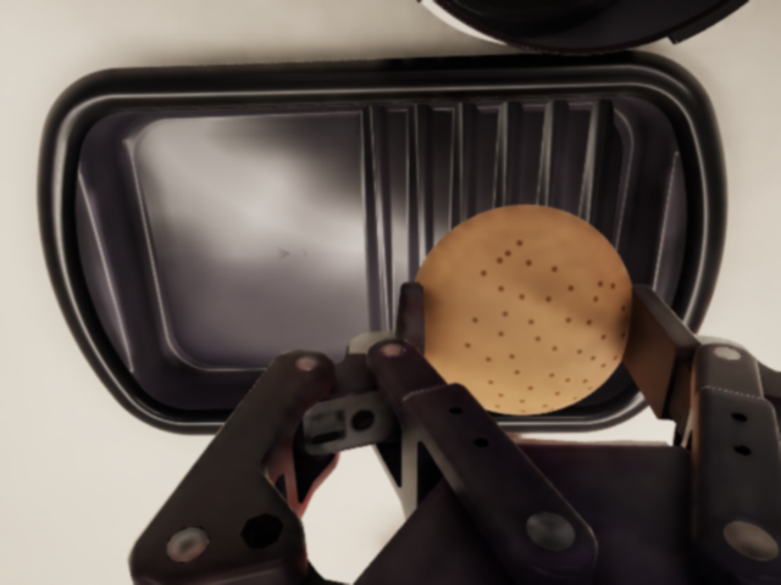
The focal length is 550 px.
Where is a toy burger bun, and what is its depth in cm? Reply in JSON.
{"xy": [510, 295], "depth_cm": 14.7}
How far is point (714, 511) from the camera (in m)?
0.075
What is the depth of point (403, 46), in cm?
20.7
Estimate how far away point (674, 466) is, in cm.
9.2
